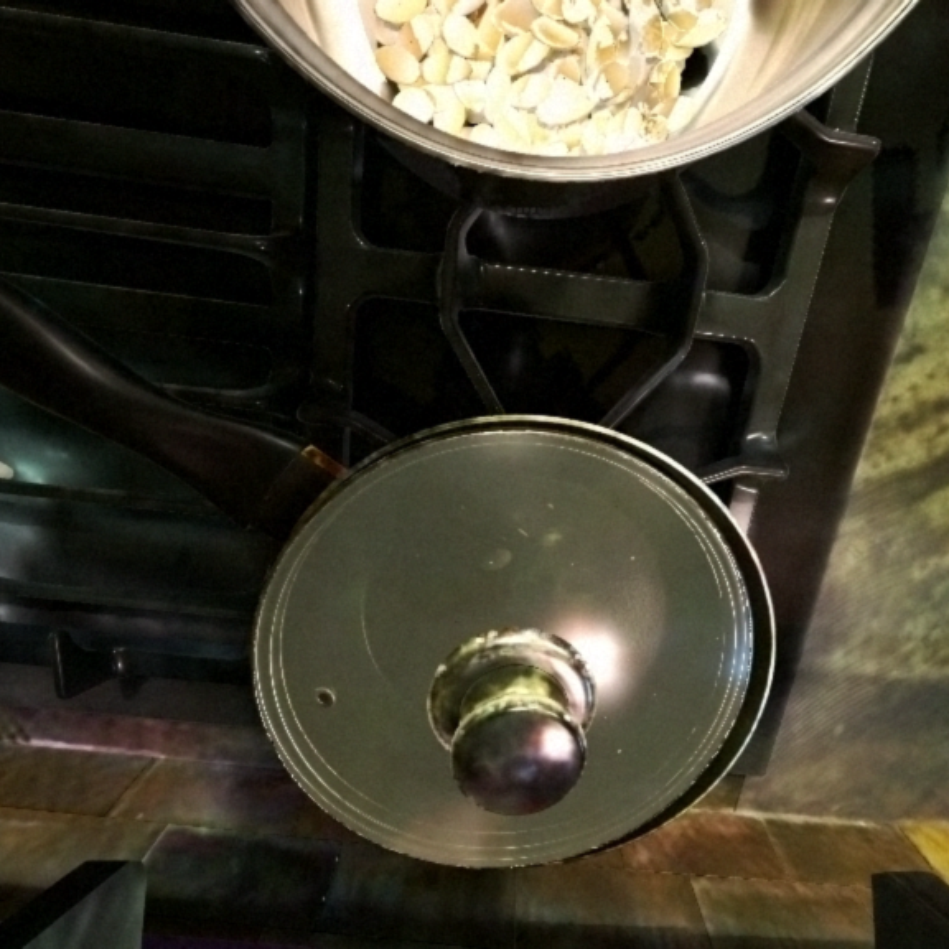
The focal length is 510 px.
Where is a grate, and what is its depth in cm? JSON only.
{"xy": [340, 190], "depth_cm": 22.2}
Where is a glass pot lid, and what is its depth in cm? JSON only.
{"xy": [547, 661], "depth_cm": 17.4}
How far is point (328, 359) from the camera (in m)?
0.240
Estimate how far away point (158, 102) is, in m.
0.235
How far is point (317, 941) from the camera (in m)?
0.246
